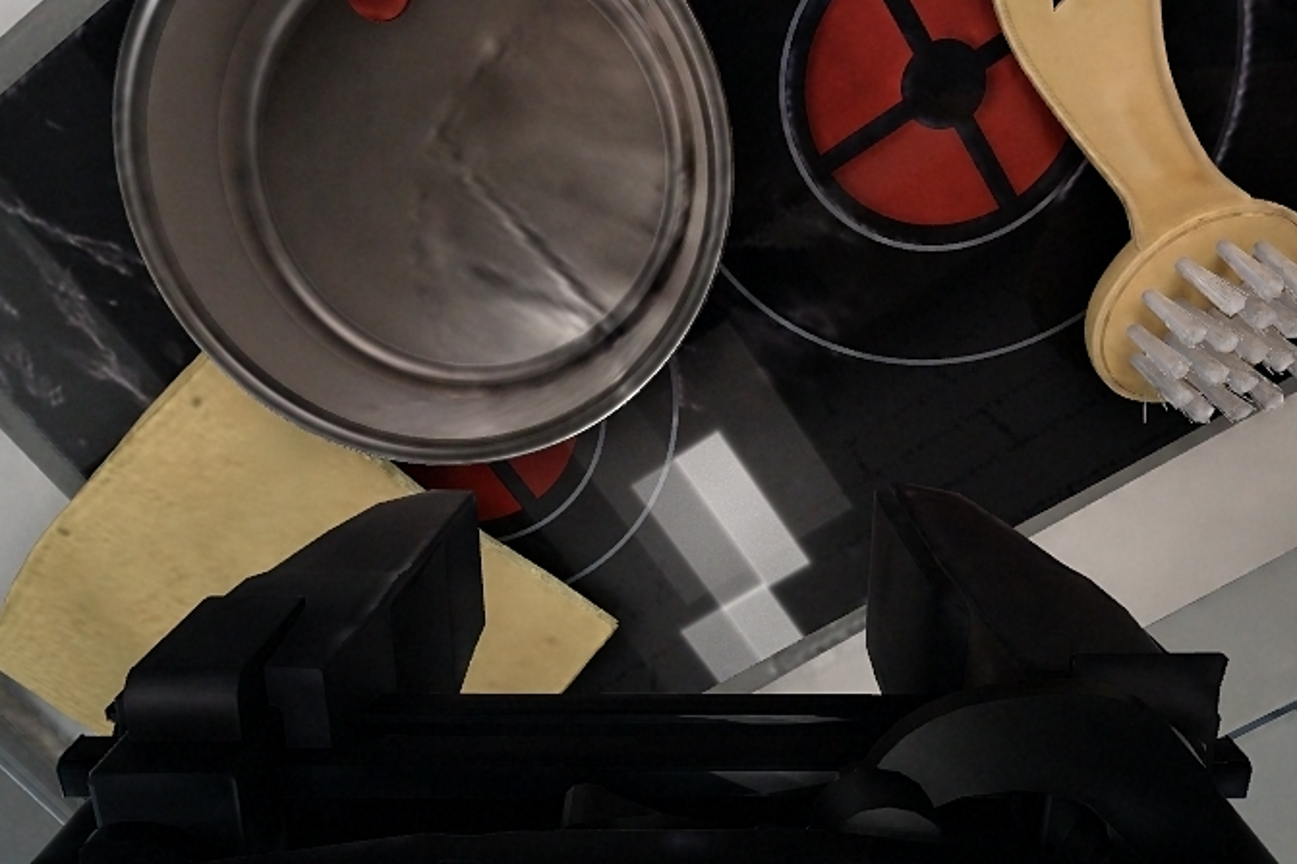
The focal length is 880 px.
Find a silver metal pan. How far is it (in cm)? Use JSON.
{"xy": [416, 201], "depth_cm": 16.8}
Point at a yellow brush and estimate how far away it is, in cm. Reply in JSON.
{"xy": [1209, 287], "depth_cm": 14.5}
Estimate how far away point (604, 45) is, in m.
0.159
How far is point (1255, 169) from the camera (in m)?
0.166
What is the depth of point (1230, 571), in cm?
19.6
